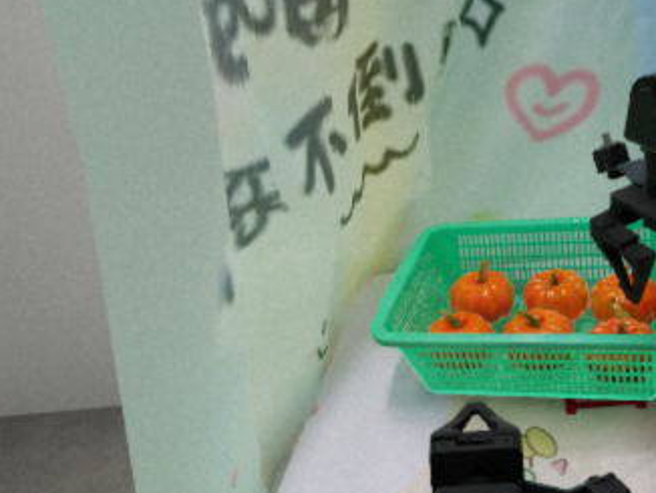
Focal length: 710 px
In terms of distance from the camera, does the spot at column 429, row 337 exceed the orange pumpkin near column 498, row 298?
no

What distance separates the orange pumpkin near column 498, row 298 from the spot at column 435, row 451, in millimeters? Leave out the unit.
423

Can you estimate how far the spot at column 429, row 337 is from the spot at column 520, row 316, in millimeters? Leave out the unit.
138

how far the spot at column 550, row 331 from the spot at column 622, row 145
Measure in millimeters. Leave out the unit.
232

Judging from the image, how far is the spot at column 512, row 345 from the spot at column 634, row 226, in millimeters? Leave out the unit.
277

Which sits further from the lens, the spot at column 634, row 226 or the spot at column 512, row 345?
spot at column 634, row 226

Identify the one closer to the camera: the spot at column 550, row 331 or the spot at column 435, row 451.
spot at column 435, row 451

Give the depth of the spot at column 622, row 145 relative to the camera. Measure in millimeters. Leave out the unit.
653

